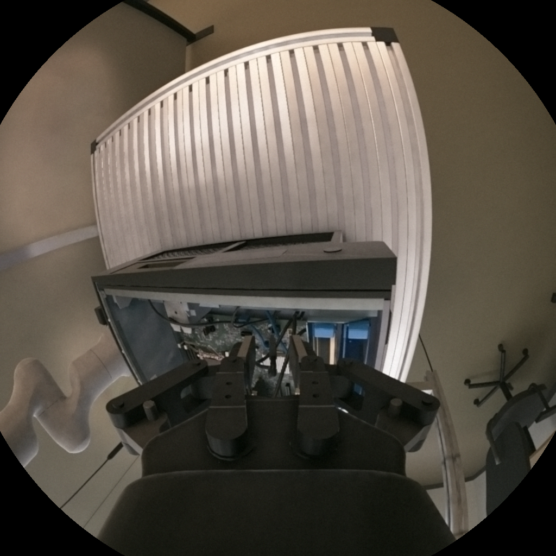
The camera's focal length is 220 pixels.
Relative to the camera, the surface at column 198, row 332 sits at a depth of 17.3 inches.
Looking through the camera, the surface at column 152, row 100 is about 12.5 inches away.
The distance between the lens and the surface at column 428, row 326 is 42.7 inches.
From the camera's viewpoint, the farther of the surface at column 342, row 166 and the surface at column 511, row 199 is the surface at column 511, row 199.
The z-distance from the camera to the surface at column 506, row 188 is 26.0 inches.
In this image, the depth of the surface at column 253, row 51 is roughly 9.3 inches.
